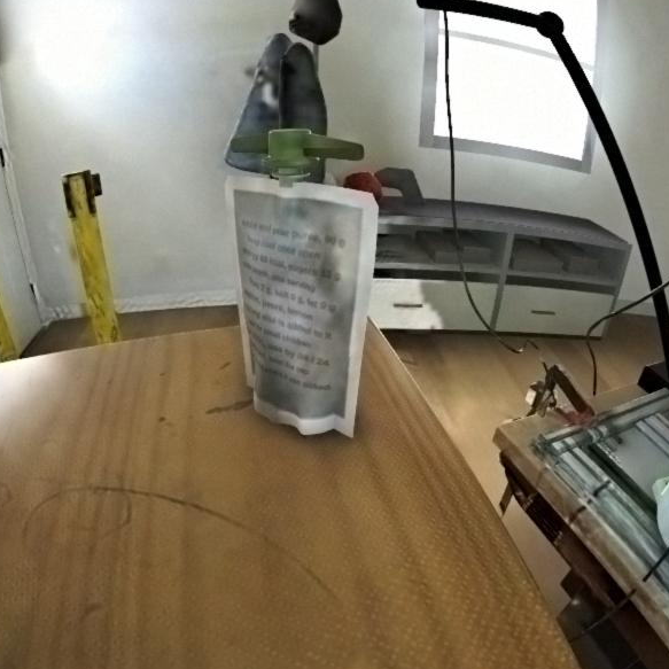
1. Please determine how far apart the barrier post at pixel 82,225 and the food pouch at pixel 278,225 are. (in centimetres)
92.3
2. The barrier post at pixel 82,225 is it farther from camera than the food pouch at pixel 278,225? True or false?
True
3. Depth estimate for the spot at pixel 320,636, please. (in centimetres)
12.3
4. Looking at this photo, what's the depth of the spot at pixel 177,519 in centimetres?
16.1
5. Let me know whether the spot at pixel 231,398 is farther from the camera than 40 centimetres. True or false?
False
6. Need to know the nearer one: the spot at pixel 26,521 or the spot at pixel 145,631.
spot at pixel 145,631
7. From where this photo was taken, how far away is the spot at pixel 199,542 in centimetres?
15.2
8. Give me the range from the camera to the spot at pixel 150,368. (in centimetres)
25.4
